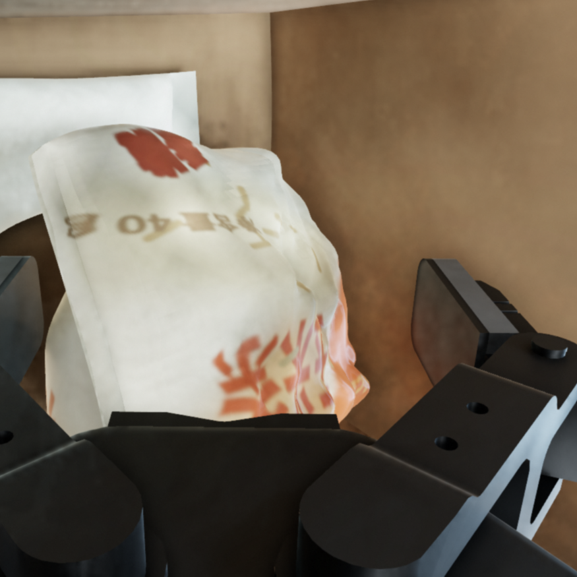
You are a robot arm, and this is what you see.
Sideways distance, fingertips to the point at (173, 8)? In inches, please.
0.5 in to the left.
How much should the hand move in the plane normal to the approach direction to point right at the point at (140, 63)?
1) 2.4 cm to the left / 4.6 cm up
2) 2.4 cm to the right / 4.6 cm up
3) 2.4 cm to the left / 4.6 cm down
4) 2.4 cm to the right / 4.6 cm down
1) 2.4 cm to the left / 4.6 cm up
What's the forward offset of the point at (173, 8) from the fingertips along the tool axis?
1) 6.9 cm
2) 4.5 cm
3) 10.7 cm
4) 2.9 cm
4) 2.9 cm
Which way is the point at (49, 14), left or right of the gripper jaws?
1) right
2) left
2) left
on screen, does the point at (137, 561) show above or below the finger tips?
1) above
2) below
2) below
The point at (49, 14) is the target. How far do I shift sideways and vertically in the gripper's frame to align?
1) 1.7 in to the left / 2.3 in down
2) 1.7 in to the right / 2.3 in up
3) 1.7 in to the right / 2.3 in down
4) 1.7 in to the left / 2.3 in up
4) 1.7 in to the left / 2.3 in up
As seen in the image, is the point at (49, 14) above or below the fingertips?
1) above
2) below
1) above
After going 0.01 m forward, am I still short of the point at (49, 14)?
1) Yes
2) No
1) Yes
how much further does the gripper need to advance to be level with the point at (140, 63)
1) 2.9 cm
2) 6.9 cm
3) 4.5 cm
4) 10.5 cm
3) 4.5 cm
